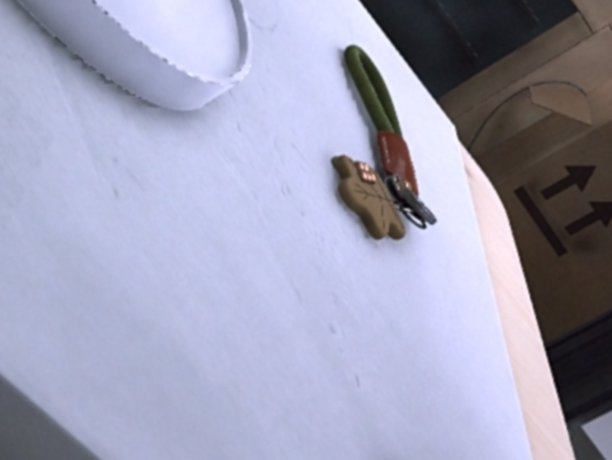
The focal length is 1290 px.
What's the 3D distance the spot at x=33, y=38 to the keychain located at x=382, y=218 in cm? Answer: 21.9
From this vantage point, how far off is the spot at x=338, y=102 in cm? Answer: 60.9
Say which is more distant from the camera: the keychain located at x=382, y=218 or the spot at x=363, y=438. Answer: keychain located at x=382, y=218
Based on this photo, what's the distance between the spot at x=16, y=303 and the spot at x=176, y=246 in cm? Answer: 9.1
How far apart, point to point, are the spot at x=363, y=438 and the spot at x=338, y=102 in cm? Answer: 22.9
